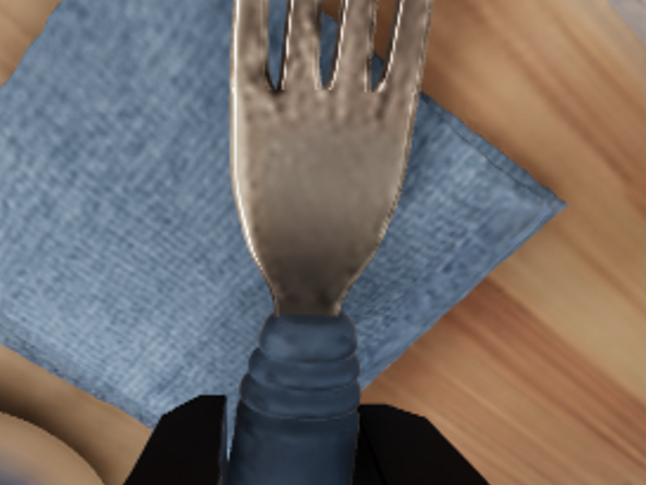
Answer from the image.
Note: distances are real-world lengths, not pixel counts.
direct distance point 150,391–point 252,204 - 2.7 in.
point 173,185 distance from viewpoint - 3.6 in.
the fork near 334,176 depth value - 2.7 in.
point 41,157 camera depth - 3.4 in.
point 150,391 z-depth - 4.3 in.
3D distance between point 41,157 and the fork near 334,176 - 2.4 in.
